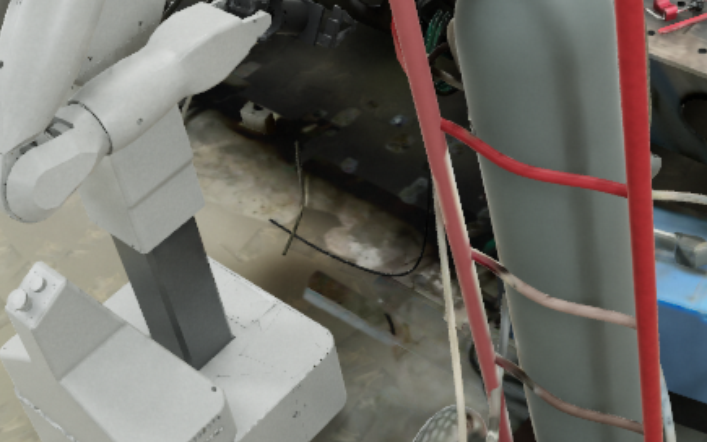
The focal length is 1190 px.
Let me know the depth of point 260,316.
A) 3 ft
B) 5 ft
C) 2 ft
D) 8 ft
-> D
Which object has the greater depth, point 166,413 or point 75,109?
A) point 75,109
B) point 166,413
-> B
How distant is point 642,345 from point 23,254?
A) 4 ft
B) 6 ft
-> B
Which one's nearer, point 23,254 or point 607,143?
A) point 23,254
B) point 607,143
-> B
